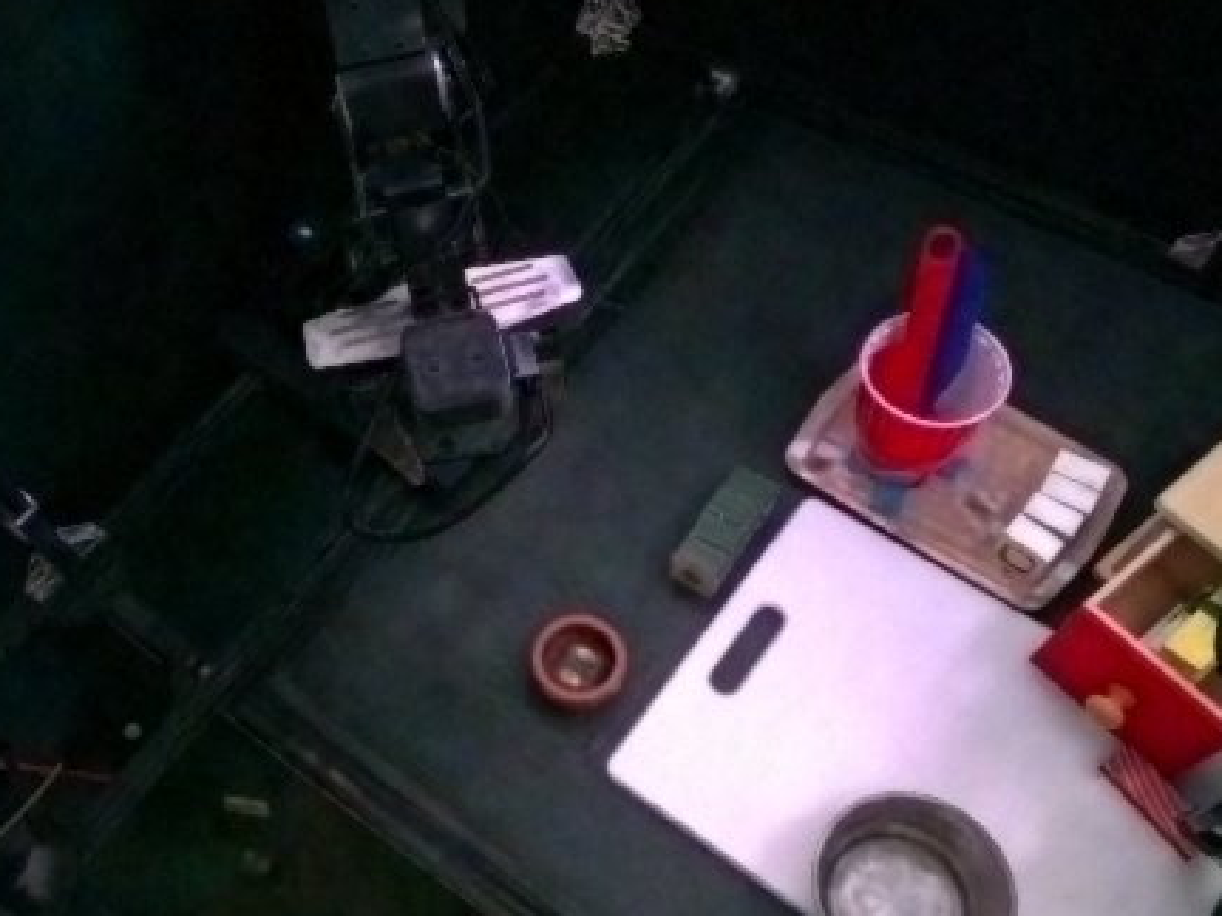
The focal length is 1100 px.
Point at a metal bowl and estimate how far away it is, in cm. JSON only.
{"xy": [922, 894], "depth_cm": 71.6}
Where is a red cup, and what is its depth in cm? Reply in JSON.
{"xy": [903, 443], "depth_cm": 78.4}
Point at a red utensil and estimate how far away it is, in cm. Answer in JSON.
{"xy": [911, 361], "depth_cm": 78.9}
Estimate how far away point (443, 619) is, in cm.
84.6
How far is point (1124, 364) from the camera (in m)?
0.885
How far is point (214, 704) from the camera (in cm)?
82.9
